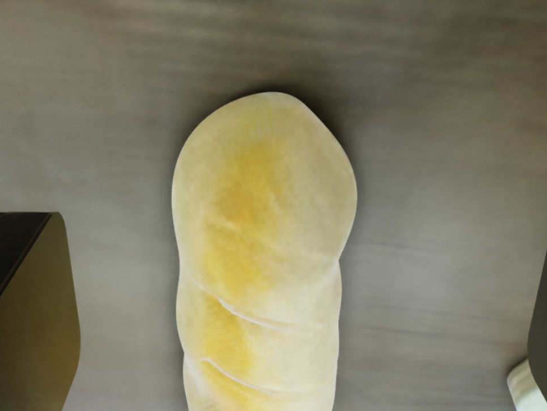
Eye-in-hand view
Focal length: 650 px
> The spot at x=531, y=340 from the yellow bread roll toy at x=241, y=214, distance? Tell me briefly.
~42 mm
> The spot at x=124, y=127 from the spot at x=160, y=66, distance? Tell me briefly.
~14 mm
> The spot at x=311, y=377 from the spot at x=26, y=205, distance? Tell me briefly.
~63 mm
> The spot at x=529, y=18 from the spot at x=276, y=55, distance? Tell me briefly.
~39 mm
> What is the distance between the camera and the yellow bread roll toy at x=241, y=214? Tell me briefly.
Maybe 94 mm.
